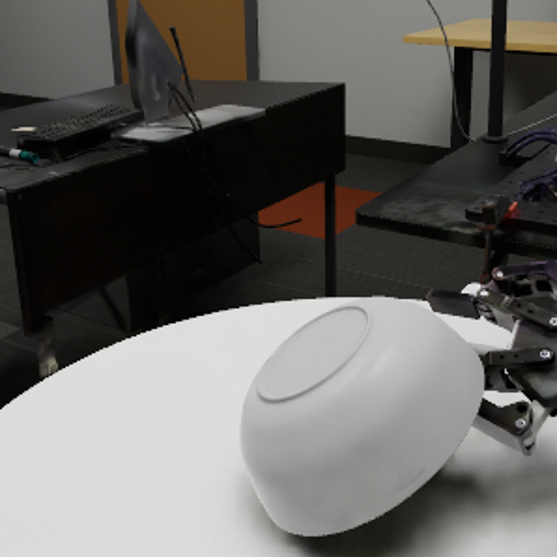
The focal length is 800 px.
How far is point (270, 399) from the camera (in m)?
0.489
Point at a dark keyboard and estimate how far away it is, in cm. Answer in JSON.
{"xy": [42, 142], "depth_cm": 130.6}
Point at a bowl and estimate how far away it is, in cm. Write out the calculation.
Position in the image: (397, 361)
Edge pixels: (262, 504), (444, 322)
Span in pixels = √((444 − 262)² + (504 − 322)²) = 257 px
Actual span ≈ 15.6 cm
Distance = focal length × actual span / span in pixels = 800 × 15.6 / 257 = 48.6 cm
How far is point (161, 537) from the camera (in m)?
0.499
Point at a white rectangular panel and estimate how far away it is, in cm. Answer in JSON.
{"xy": [212, 118], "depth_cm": 153.8}
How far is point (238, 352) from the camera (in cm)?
72.1
